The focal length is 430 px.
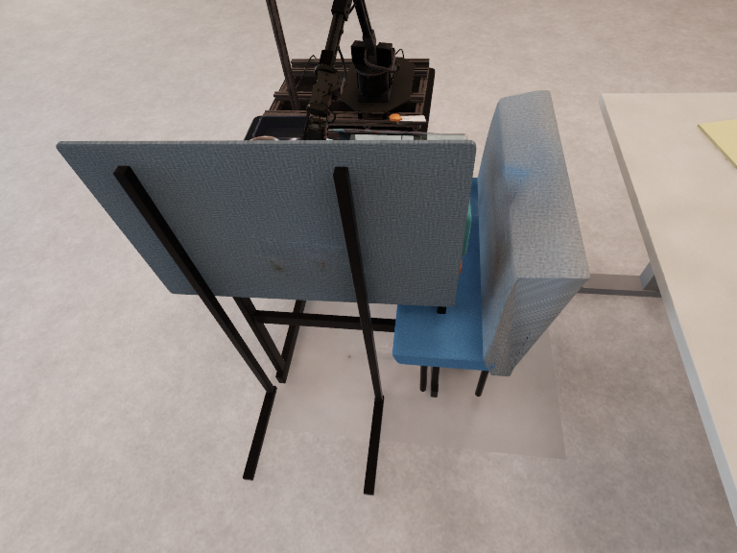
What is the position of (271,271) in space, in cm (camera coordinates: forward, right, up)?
(92.5, -20.8, 1.1)

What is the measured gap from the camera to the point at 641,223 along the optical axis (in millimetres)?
883

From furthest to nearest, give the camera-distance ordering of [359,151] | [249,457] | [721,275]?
[249,457] > [721,275] > [359,151]

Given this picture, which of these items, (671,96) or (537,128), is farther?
(671,96)

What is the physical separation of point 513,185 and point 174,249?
2.309 ft

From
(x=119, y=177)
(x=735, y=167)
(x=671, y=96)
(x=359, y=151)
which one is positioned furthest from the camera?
(x=671, y=96)

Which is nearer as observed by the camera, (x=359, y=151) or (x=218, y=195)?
(x=359, y=151)

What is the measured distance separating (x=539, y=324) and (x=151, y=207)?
75.1cm

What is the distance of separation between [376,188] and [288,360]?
37.95 inches

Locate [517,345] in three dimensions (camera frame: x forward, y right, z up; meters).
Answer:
(0.906, 0.312, -0.143)

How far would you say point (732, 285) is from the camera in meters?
0.764

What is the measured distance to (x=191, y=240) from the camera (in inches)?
34.23

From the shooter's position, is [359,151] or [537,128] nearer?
[359,151]

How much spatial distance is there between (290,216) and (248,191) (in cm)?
8.5

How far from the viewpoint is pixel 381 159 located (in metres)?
0.657

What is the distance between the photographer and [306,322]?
3.894 feet

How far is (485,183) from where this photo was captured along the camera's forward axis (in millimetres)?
1157

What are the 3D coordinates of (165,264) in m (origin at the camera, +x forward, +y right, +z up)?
(0.949, -0.444, 0.026)

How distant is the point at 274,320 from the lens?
1.201 meters

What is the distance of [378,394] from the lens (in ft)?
4.466

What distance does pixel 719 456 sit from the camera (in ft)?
2.023

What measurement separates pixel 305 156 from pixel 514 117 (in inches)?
23.64

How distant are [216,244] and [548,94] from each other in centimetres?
82.2
